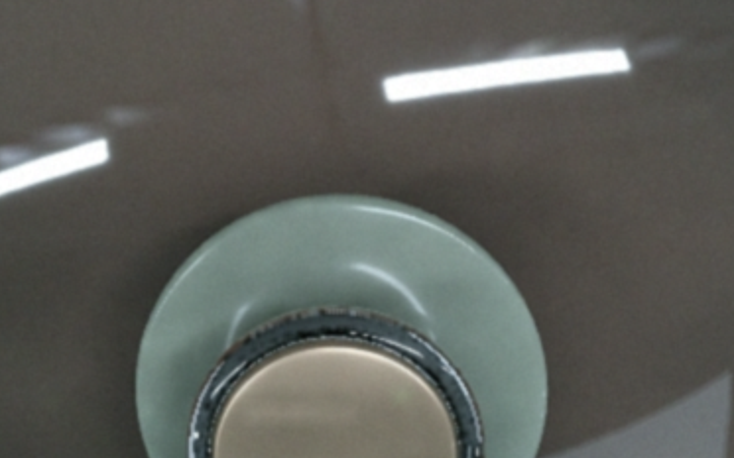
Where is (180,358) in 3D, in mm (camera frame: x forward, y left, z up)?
(223, 32, -22)

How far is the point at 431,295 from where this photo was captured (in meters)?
0.219

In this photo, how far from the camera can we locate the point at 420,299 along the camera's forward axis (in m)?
0.218

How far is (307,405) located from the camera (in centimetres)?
19.6

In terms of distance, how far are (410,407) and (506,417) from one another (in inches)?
1.30

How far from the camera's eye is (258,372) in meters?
0.196

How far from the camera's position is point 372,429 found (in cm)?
19.7

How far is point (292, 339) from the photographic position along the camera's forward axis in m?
0.196

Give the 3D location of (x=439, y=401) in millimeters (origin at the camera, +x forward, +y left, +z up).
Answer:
(197, -11, -26)

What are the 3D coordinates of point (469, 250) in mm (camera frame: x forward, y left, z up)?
(218, -17, -4)

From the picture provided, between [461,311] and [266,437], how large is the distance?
0.137 feet

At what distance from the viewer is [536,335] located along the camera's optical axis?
222 millimetres

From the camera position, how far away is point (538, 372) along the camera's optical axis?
223 mm

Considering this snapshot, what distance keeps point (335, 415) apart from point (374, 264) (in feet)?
0.102

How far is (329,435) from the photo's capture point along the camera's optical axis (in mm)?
197
